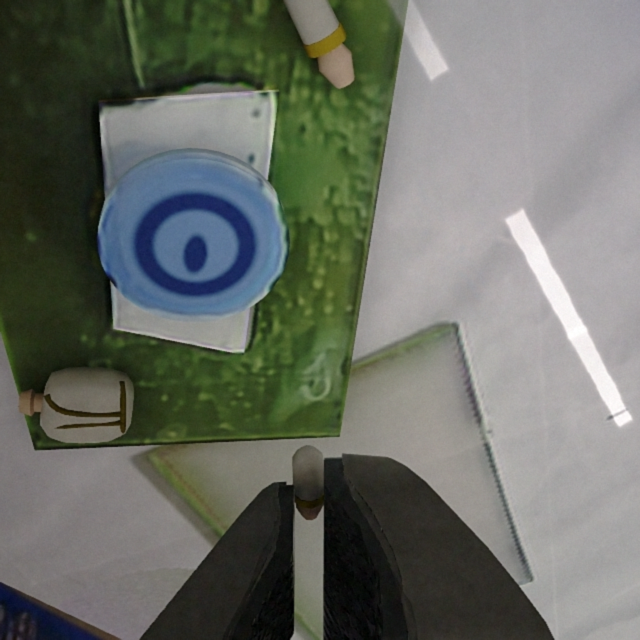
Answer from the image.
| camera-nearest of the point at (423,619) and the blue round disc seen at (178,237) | point at (423,619) |
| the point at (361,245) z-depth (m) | 0.12 |
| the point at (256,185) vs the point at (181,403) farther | point at (181,403) |
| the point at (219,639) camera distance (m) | 0.09 |
